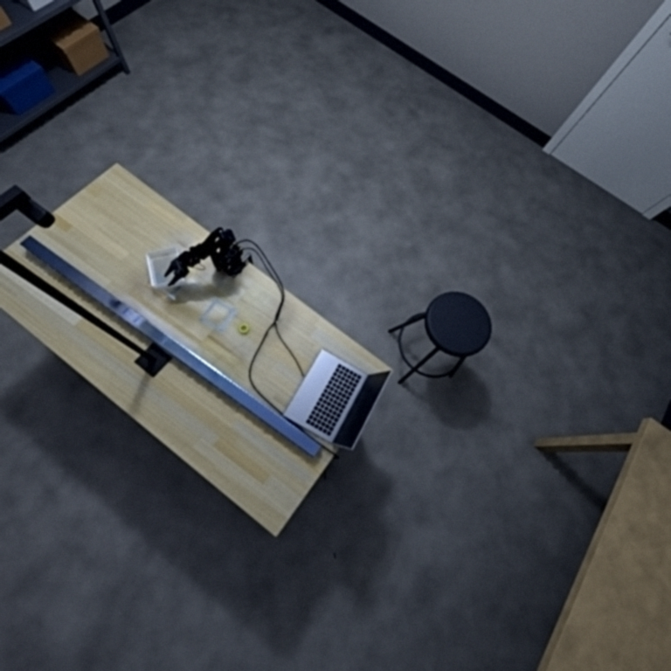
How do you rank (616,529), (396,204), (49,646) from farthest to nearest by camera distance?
(396,204) > (49,646) > (616,529)

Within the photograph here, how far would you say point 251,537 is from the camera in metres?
1.98

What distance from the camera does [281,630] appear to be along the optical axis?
1.87 meters

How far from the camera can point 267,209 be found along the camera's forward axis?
259.6 cm

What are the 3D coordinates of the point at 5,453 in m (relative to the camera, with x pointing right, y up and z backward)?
(-1.748, -0.623, -1.968)

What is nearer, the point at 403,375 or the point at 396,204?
the point at 403,375

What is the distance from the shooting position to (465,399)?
2.34 meters

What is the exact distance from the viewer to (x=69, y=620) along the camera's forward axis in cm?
178.5

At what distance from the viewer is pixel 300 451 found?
137.5 cm

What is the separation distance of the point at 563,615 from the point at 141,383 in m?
1.74

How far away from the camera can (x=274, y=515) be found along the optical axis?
1.30 m

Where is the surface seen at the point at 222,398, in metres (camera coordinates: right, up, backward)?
(-0.427, -0.239, -1.400)

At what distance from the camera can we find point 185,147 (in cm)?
267.5

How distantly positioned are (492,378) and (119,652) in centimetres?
246.9

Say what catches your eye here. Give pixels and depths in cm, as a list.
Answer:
- laptop (347,390): 145.1 cm

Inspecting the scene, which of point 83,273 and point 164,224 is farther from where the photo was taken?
point 164,224

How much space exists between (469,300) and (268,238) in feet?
4.58

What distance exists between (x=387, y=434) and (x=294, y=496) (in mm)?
1003
